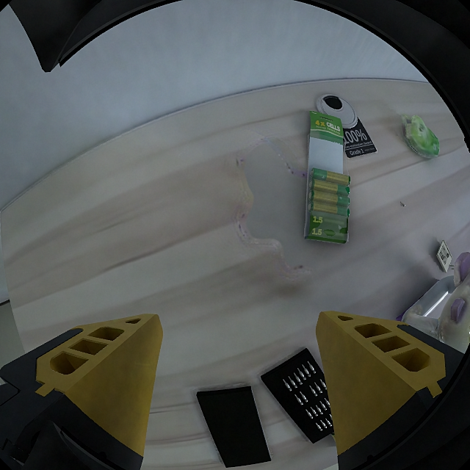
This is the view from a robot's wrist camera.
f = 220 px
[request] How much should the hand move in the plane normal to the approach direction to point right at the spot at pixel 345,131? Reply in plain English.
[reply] The alignment correction needed for the spot at pixel 345,131 in gripper coordinates is 6.0 inches to the right and 4.2 inches up.
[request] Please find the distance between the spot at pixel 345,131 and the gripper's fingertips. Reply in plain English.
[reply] The straight-line distance between the gripper tips and the spot at pixel 345,131 is 11.7 inches.
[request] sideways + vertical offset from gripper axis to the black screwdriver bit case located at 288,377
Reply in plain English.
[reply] In the wrist camera view, aligning the jaws with the black screwdriver bit case located at 288,377 takes a move of 2.3 inches to the right and 6.2 inches down.
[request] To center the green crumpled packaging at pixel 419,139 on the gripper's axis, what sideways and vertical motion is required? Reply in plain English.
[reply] The lateral and vertical move bringing the gripper in line with the green crumpled packaging is 11.5 inches to the right and 4.6 inches up.
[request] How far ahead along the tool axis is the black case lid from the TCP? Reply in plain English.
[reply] The fingertips would draw level with the black case lid after a forward move of 1.5 inches.
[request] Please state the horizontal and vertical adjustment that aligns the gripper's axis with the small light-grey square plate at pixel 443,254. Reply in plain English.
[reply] To center the small light-grey square plate at pixel 443,254 on the tool axis, the gripper moves 12.5 inches to the right and 1.8 inches down.
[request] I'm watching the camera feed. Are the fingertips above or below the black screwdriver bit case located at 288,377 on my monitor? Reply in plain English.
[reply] The fingertips appear above the black screwdriver bit case located at 288,377 in the shot.
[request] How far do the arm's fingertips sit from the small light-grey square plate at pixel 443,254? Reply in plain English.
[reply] Distance from the claw tips to the small light-grey square plate is estimated at 13.7 inches.
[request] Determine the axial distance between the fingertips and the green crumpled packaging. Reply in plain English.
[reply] Only counting the approach direction, the green crumpled packaging is forward of the fingertip plane by 8.6 inches.
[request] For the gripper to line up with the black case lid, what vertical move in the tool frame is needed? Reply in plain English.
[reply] On the wrist cam picture, the black case lid is away from where the fingers aim, vertically, by 7.9 inches down.
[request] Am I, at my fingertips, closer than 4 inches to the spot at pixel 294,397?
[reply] No
